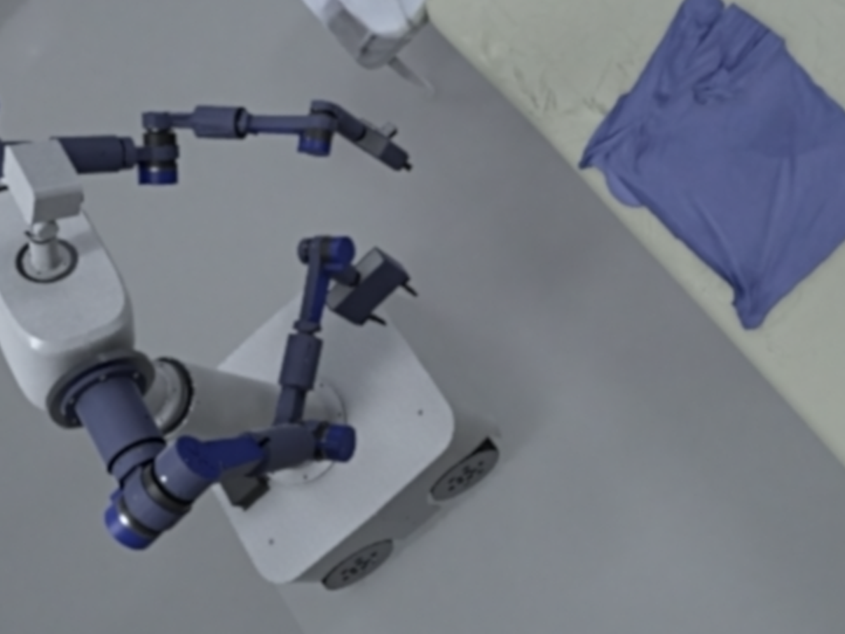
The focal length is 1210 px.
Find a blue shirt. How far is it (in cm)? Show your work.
Location: (751, 154)
Edges: (665, 226), (811, 76)
Apparent size = √((811 − 665)² + (226 − 76)²) = 209 px
Real size ≈ 40.4 cm
Distance = focal length × real size ÷ apparent size = 1210 × 40.4 ÷ 209 = 233.9 cm
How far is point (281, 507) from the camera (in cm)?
274.4
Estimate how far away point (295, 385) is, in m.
2.11
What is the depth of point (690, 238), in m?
2.35
